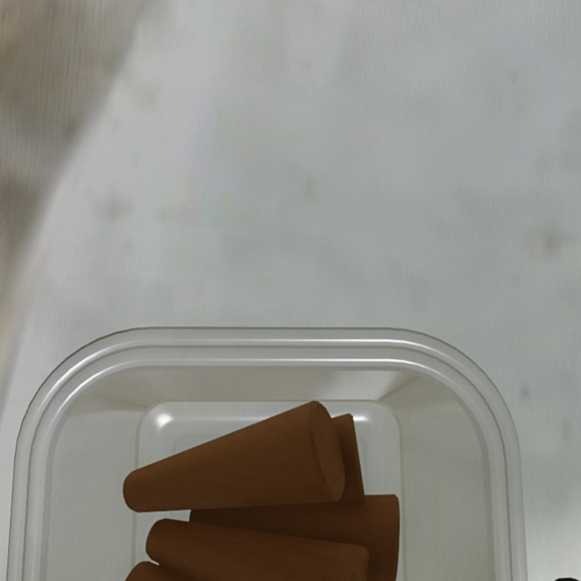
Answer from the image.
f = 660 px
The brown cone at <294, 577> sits 110 mm from the camera.
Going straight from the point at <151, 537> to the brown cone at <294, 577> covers 29 mm.
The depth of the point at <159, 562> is 121 mm.
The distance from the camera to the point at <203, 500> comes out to 115 mm.
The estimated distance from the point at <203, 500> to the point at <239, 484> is 9 mm.
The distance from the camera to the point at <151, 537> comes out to 121 mm.
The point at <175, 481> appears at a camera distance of 117 mm.
